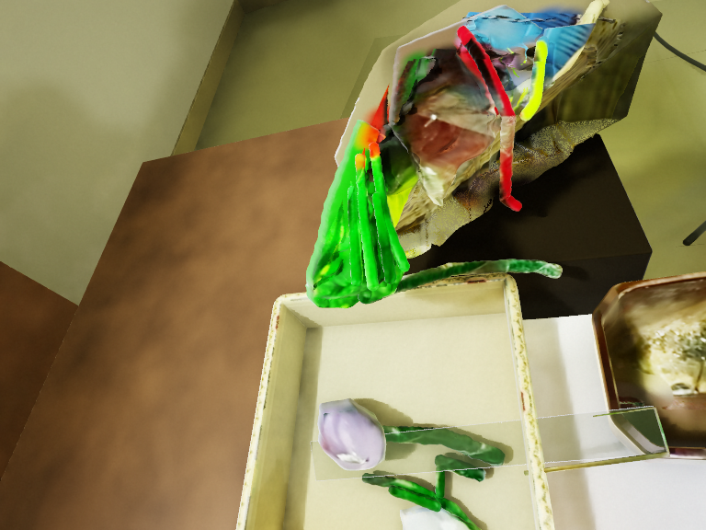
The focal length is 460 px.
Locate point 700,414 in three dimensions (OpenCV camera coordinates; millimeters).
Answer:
(243, 105, 322)

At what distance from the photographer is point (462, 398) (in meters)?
0.39

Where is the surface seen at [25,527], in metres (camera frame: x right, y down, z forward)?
(-0.331, 0.265, 0.465)

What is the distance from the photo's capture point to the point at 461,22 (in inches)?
13.47

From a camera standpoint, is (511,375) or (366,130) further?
(511,375)

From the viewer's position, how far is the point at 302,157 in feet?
2.07

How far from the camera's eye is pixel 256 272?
1.790 ft

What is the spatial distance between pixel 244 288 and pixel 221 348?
0.07 metres

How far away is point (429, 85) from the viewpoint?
12.52 inches

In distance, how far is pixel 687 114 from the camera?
1.13 metres

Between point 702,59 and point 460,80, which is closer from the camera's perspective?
point 460,80

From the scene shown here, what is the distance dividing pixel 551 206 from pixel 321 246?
228 mm

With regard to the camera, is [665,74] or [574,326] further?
[665,74]

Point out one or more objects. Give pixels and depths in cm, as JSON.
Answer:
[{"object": "lilac craft flower", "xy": [340, 428], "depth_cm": 35.9}]

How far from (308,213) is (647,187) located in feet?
2.94

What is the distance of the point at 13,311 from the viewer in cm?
62.7

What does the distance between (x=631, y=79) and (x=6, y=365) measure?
0.78 m

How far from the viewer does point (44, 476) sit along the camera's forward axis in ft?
1.61
